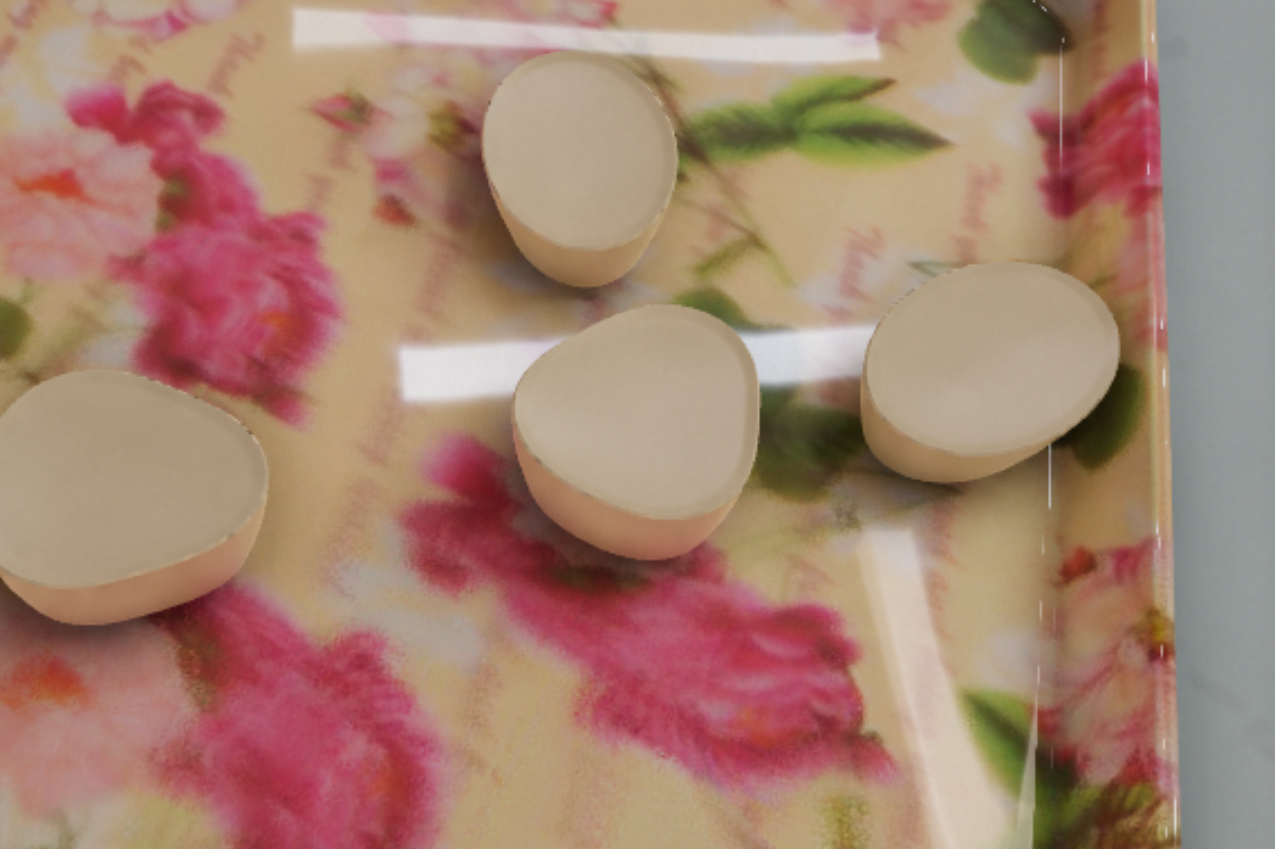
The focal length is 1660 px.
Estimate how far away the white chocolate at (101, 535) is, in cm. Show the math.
True span ≈ 3.1 cm
Edge pixels: (67, 622), (163, 383)
Span in the image = √((163 - 67)² + (622 - 383)²) = 258 px
Depth = focal length · true span / span in the image = 1660 · 3.1 / 258 = 19.9 cm
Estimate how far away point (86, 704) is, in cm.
19.7
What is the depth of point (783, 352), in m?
0.238
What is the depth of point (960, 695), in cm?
20.7
